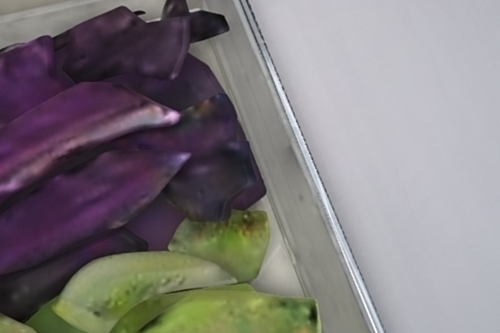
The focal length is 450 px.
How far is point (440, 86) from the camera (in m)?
0.195
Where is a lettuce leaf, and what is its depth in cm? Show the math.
Location: (153, 275)
Edge pixels: (58, 315), (199, 257)
Span in pixels = √((199 - 58)² + (315 - 257)²) = 152 px
Physical span ≈ 4.4 cm
Distance from the camera = focal length × physical span / span in pixels = 450 × 4.4 / 152 = 13.0 cm
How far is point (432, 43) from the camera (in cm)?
20.3
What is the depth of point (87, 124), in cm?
14.8
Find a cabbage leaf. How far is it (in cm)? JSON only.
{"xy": [73, 112], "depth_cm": 14.9}
